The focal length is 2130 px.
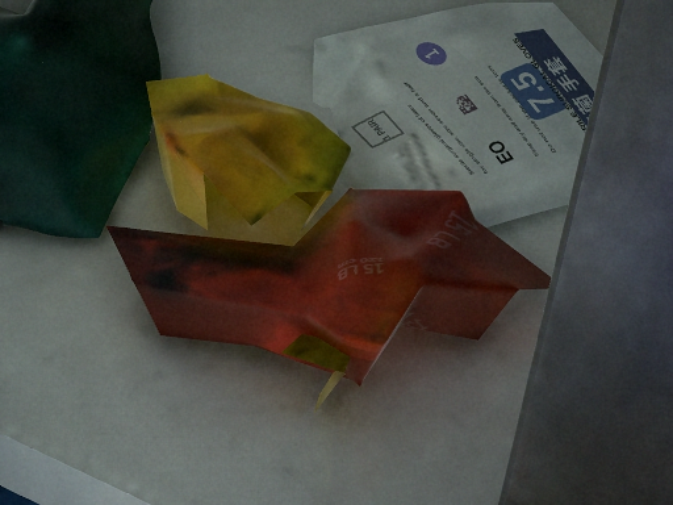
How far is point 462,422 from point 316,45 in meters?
0.22

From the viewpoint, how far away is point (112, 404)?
0.87m

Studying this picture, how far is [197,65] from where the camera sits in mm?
1004

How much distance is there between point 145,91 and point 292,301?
6.65 inches

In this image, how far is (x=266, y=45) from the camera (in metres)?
1.02

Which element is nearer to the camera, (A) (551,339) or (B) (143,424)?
(A) (551,339)

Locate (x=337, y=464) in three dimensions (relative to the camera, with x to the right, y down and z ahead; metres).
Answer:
(0.000, 0.086, 0.862)

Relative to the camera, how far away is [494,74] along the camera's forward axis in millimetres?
1010

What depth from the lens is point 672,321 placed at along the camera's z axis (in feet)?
1.65

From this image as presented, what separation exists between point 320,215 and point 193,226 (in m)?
0.06

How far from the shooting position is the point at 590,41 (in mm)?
1039

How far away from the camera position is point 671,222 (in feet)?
1.58

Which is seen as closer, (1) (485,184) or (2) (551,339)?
(2) (551,339)

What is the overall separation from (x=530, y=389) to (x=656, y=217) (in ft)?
0.27

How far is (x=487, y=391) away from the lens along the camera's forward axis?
2.932ft

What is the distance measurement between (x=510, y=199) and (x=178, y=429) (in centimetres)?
19.5

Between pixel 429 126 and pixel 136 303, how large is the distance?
17.0cm

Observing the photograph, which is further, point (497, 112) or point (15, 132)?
point (497, 112)

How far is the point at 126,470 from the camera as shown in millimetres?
851

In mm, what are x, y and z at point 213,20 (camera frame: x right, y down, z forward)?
(-59, -112, 1025)

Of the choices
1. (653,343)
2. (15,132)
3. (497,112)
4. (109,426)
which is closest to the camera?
(653,343)

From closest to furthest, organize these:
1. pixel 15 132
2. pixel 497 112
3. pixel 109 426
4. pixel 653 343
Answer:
pixel 653 343 < pixel 109 426 < pixel 15 132 < pixel 497 112

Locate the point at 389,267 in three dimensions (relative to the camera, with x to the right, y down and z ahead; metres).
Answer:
(0.021, 0.006, 0.840)
